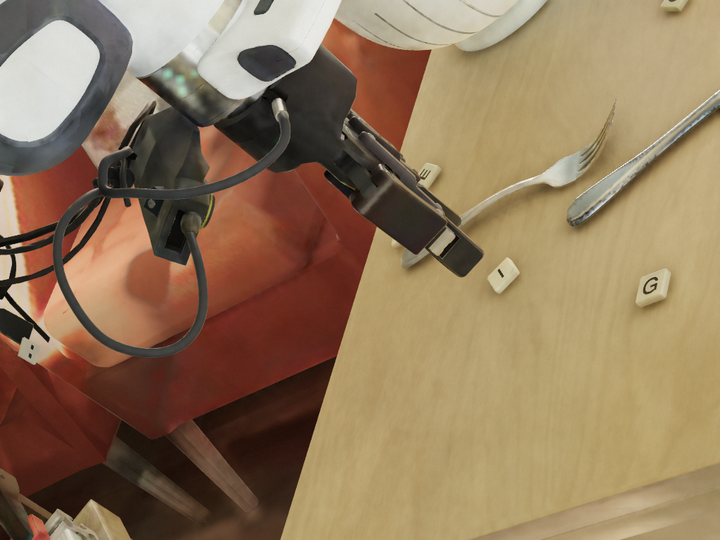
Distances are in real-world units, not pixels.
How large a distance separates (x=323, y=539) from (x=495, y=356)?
0.154 meters

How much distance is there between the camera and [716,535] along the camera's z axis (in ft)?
3.144

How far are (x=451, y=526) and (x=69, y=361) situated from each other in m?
1.772

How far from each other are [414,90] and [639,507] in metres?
1.507

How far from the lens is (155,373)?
8.630 ft

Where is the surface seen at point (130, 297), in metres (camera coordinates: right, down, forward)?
(-0.312, 0.038, 2.476)

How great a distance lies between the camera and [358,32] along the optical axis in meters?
1.321

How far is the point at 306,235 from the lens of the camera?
2346mm

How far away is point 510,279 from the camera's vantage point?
111.6 cm

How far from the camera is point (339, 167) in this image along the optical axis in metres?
1.026

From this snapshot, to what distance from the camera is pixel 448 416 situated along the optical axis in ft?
3.551

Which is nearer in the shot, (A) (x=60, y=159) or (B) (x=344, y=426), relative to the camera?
(A) (x=60, y=159)

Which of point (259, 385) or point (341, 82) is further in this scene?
point (259, 385)

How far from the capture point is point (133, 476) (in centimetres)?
290.4

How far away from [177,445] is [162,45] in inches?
73.56

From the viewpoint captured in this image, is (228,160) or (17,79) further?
(228,160)

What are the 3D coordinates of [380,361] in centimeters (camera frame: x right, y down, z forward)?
(1.3, 6.0, 118.2)

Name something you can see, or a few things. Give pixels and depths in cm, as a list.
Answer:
- silver fork [569,164]: 114.5 cm
- letter tile [658,284]: 99.3 cm
- butter knife [602,193]: 108.8 cm
